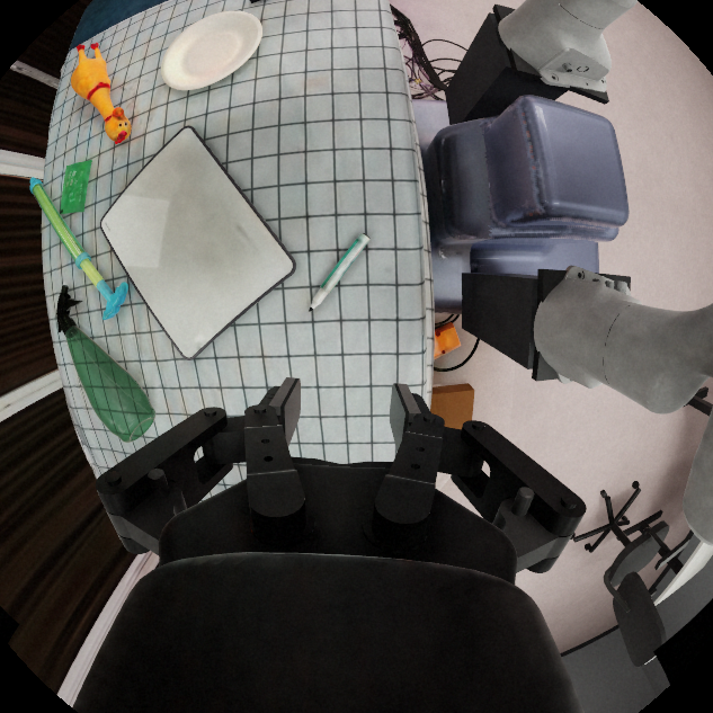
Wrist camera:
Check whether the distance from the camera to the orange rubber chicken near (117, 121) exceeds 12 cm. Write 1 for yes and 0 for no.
1
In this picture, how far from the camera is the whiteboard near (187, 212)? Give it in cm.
36.3 cm
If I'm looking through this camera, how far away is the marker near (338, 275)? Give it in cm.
38.4 cm
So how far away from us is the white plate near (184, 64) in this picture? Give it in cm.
29.1 cm
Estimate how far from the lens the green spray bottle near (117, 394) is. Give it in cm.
36.7 cm
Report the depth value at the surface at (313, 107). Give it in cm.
33.1 cm
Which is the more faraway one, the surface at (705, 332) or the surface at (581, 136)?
the surface at (581, 136)
